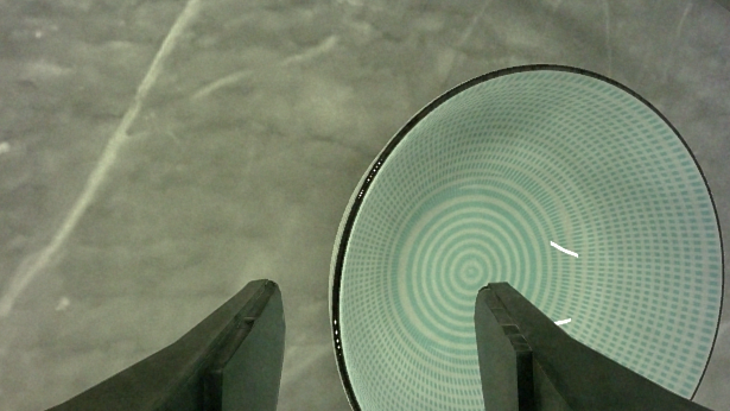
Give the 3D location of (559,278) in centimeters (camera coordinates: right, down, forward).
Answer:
(6.1, 2.3, 23.6)

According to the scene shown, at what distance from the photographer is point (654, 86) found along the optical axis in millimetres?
265

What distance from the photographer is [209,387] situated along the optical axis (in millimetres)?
102

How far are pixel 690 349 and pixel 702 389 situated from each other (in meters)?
0.084

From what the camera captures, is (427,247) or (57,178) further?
(427,247)

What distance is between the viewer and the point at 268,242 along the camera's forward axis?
0.732 feet

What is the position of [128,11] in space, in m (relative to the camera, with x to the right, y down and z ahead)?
(-0.064, -0.053, 0.207)

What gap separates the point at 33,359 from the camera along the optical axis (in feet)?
0.670

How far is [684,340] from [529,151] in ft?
0.228

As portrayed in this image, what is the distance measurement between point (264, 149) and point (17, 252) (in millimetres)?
71

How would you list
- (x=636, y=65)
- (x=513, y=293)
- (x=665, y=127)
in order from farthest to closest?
(x=636, y=65) > (x=665, y=127) > (x=513, y=293)

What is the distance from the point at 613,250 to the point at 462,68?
74mm

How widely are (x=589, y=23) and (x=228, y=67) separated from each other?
0.406ft

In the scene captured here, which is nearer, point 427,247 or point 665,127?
point 665,127

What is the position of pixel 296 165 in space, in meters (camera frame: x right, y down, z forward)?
(-0.020, -0.012, 0.225)

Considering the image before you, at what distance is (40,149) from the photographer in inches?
7.96

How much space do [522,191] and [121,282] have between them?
0.394ft

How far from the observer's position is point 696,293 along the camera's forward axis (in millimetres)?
211

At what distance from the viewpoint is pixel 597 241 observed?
0.756ft

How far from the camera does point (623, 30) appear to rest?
0.260 metres

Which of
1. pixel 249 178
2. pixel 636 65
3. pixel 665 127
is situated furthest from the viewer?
pixel 636 65

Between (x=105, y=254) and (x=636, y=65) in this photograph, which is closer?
(x=105, y=254)

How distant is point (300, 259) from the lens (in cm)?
22.7
